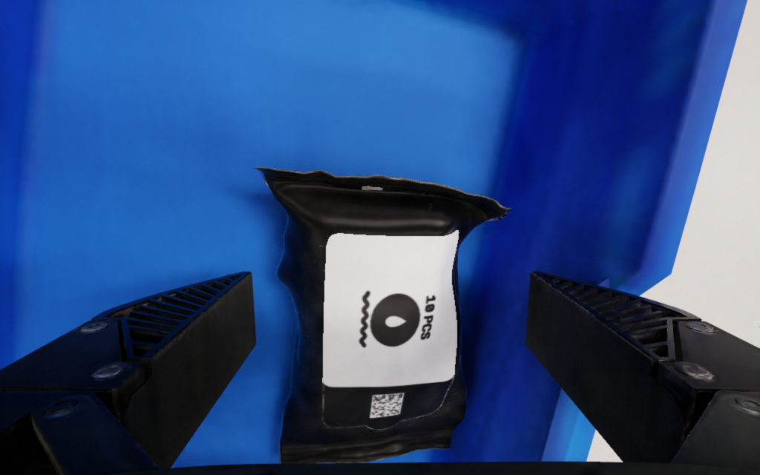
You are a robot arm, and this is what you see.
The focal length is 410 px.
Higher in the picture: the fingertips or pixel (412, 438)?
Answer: The fingertips
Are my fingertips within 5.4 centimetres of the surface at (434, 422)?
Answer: No
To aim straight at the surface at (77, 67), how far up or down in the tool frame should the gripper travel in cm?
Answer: up: 8.3
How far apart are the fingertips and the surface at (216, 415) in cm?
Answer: 10.5
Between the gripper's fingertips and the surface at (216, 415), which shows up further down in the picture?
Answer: The surface at (216, 415)
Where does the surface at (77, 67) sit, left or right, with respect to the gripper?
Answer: left
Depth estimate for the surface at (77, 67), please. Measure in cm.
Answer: 15.3
